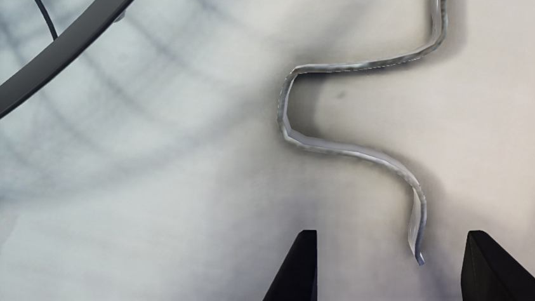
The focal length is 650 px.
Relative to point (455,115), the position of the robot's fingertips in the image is lower.
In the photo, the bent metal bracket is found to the right of the gripper.
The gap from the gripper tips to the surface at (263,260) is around 6.9cm.
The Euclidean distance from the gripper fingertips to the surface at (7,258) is 12.1cm.
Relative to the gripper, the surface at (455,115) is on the right.
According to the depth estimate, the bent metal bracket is 17.1cm from the camera.
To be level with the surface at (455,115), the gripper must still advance 6.1cm.
